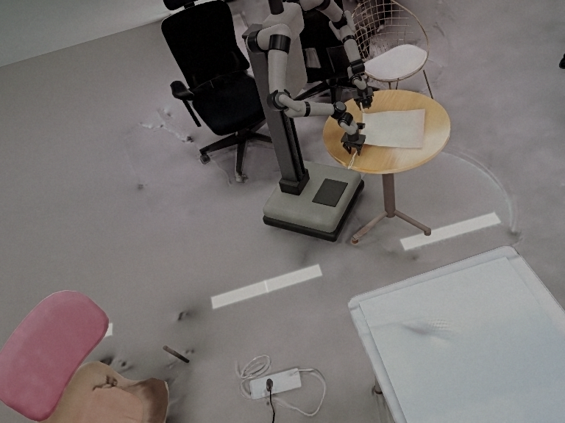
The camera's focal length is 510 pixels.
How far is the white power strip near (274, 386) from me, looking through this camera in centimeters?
245 cm from the camera.
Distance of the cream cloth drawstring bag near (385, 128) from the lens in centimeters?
244 cm or so.
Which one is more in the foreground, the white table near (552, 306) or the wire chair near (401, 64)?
The white table is in front.
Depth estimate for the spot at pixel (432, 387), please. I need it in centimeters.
Its depth is about 152 cm.
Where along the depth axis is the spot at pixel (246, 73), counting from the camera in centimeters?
Close to 361 cm.
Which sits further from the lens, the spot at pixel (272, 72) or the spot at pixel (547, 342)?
It would be the spot at pixel (272, 72).
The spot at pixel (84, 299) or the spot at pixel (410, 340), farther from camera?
The spot at pixel (84, 299) is deeper.
